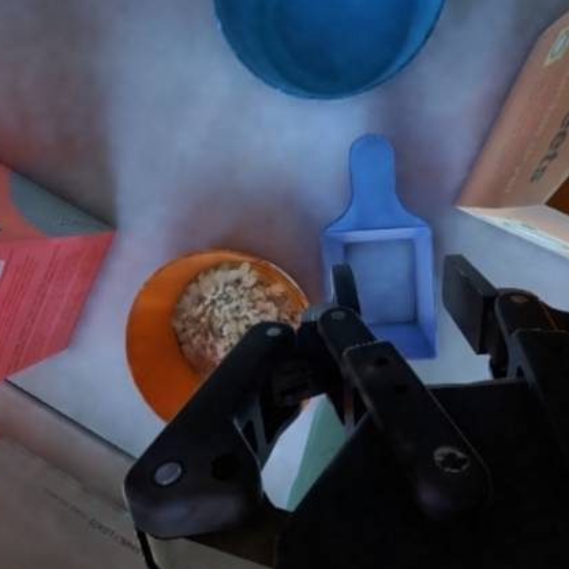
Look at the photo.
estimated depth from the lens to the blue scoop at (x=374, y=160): 224 mm
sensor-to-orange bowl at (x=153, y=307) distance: 273 mm
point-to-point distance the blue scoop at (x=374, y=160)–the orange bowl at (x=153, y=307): 163 mm
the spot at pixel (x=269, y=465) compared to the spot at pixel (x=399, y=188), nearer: The spot at pixel (x=399, y=188)
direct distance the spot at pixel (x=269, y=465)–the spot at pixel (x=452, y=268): 229 mm
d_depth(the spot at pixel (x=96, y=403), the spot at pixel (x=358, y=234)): 92 mm
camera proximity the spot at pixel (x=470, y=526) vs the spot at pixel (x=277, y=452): The spot at pixel (x=470, y=526)
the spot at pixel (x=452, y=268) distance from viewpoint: 149 mm
